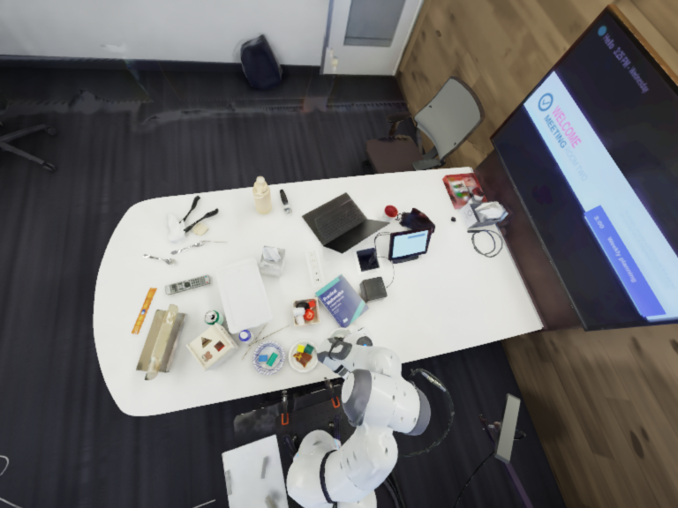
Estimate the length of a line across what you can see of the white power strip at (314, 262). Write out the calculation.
Actual span ≈ 23.5 cm
Edge pixels: (311, 247), (319, 287)
Apparent span = sqrt((319 - 311)^2 + (287 - 247)^2) = 41 px
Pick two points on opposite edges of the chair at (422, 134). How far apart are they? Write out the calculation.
Actual span ≈ 54.2 cm
Edge pixels: (408, 111), (442, 166)
Apparent span = sqrt((442 - 408)^2 + (166 - 111)^2) = 65 px
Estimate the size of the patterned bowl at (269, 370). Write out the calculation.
Actual span ≈ 14.8 cm
Edge pixels: (268, 341), (268, 374)
Apparent span = 374 - 341 = 33 px
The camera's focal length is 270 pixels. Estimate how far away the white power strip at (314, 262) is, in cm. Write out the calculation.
Depth = focal length * actual span / apparent span = 270 * 23.5 / 41 = 154.8 cm
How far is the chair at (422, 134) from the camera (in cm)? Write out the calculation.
Depth = focal length * actual span / apparent span = 270 * 54.2 / 65 = 225.1 cm
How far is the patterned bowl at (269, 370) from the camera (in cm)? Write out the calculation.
Depth = focal length * actual span / apparent span = 270 * 14.8 / 33 = 121.1 cm
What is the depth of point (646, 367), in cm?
142.5
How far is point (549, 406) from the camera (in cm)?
199.7
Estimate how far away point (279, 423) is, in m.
1.073
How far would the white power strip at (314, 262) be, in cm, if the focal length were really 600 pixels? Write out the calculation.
Depth = focal length * actual span / apparent span = 600 * 23.5 / 41 = 343.9 cm
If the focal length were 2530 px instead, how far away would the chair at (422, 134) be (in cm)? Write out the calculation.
Depth = focal length * actual span / apparent span = 2530 * 54.2 / 65 = 2109.6 cm
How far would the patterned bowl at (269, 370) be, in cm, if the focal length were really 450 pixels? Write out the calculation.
Depth = focal length * actual span / apparent span = 450 * 14.8 / 33 = 201.8 cm
